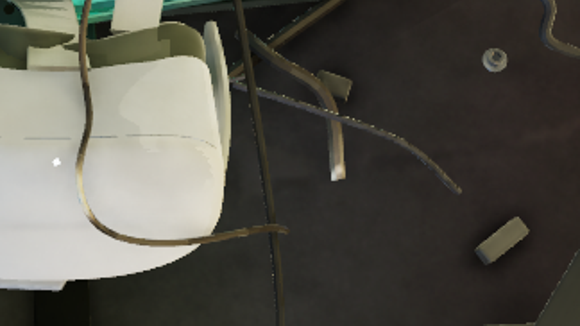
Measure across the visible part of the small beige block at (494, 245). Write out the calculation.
True size ≈ 3.0 cm
Opposite edges: (479, 258), (522, 224)
Apparent size = sqrt((522 - 479)^2 + (258 - 224)^2) = 55 px
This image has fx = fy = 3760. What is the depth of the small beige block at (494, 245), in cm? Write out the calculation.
Depth = focal length * true size / apparent size = 3760 * 3.0 / 55 = 205.1 cm
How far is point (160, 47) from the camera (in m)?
1.860
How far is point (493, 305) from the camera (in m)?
2.020
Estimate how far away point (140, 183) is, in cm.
180.4
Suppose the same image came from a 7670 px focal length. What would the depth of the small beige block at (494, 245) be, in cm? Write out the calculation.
Depth = focal length * true size / apparent size = 7670 * 3.0 / 55 = 418.4 cm
